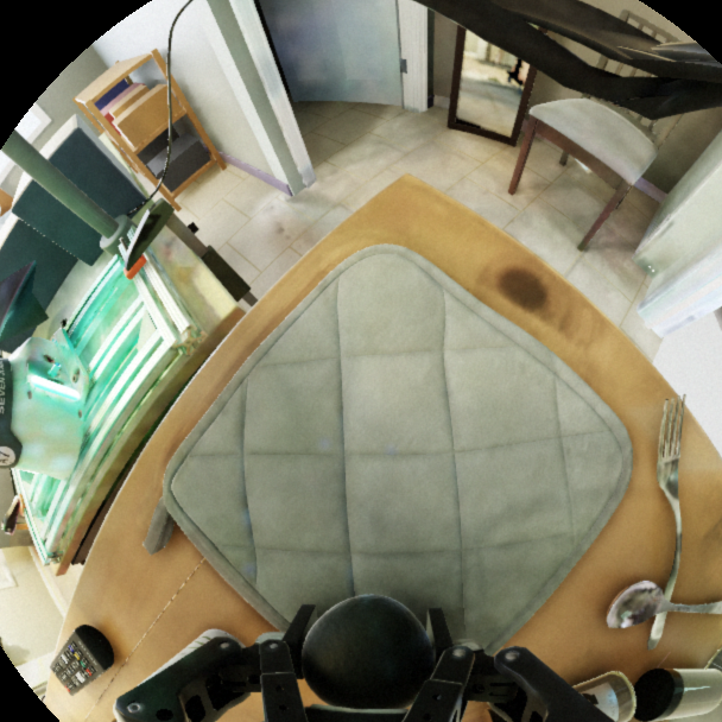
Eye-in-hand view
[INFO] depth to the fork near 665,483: 12.0 cm
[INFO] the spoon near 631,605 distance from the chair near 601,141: 125.5 cm
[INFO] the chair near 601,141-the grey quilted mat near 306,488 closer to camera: the grey quilted mat
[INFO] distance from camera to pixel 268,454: 15.7 cm
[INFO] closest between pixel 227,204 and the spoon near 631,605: the spoon near 631,605
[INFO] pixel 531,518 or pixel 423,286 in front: pixel 531,518
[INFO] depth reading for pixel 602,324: 15.6 cm
